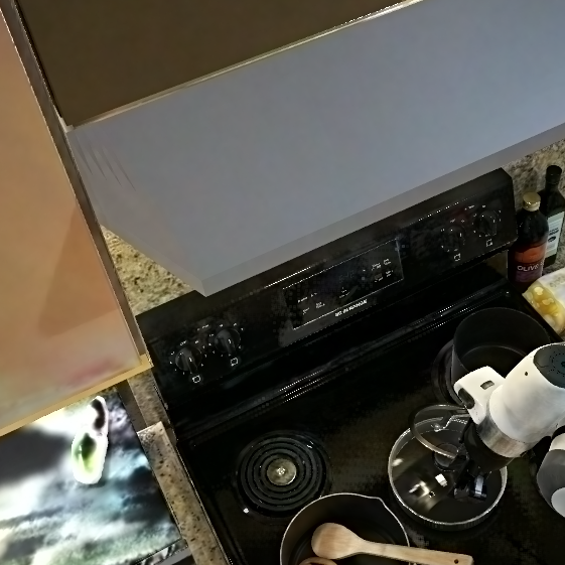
Looking through the camera, the wooden spoon at (344, 541) is about 4.7 ft away.
The distance of the wooden spoon at (344, 541) from point (331, 435) is about 0.8 ft.
The z-distance from the camera to point (293, 268) is 5.0 ft.
Relative to the camera, point (545, 212) sits at a depth of 5.7 ft.
From the lens, point (179, 415) is about 5.3 ft away.
